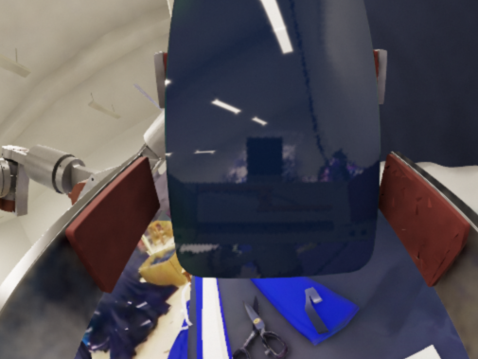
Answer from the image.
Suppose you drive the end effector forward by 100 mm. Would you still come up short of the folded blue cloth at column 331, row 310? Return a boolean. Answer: True
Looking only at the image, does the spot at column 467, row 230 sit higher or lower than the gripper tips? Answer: Lower
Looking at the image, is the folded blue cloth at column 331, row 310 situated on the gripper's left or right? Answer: right
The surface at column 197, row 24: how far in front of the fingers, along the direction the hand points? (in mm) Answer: 16
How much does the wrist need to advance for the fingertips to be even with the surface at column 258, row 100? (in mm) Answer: 5
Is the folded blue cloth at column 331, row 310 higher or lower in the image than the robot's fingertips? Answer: Lower
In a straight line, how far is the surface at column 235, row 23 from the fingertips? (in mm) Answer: 58
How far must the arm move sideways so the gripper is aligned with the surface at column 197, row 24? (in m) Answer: 0.025 left
